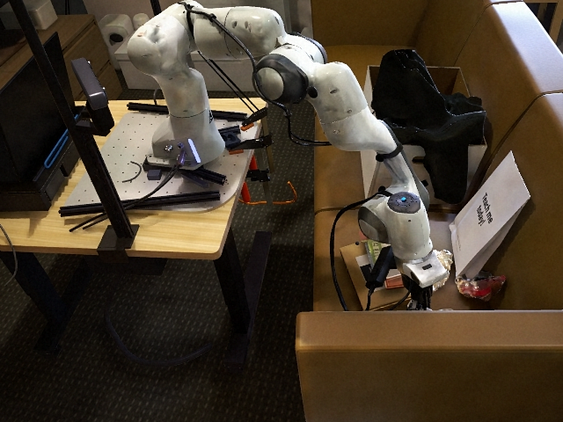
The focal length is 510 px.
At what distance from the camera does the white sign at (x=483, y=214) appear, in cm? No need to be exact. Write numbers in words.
one hundred forty centimetres
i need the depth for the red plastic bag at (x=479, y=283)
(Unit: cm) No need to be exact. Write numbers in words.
one hundred thirty-six centimetres
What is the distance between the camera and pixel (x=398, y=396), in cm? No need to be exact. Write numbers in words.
one hundred sixteen centimetres
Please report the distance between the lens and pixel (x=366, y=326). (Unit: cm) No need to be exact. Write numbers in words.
one hundred seven centimetres
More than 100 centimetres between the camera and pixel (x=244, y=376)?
yep
